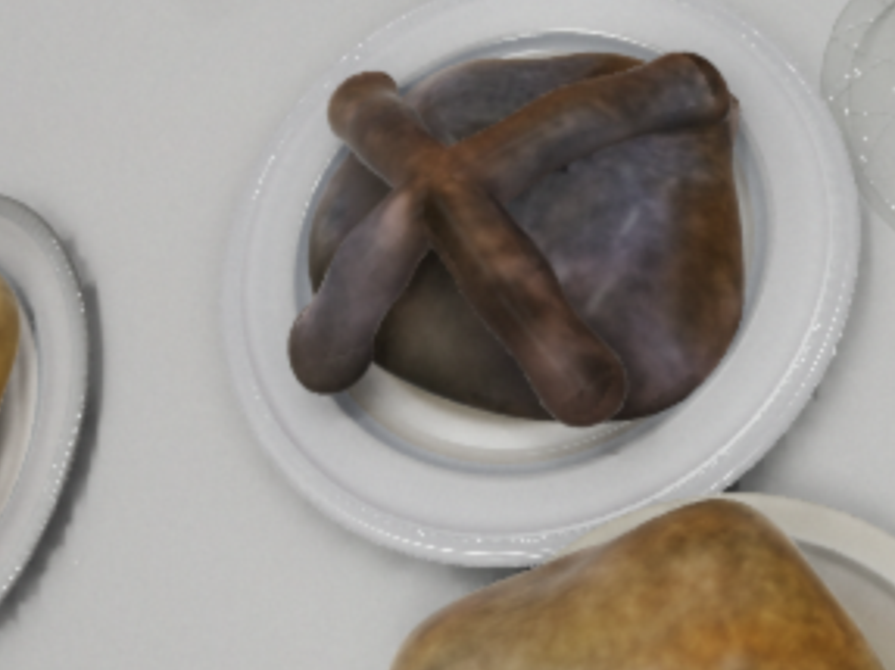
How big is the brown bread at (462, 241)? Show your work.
Physical span ≈ 12.1 cm
Edge pixels: (309, 245), (742, 236)
Apparent span = √((742 − 309)² + (245 − 236)²) = 433 px
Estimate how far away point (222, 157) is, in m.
0.321
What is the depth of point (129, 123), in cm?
33.9
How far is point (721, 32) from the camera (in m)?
0.267
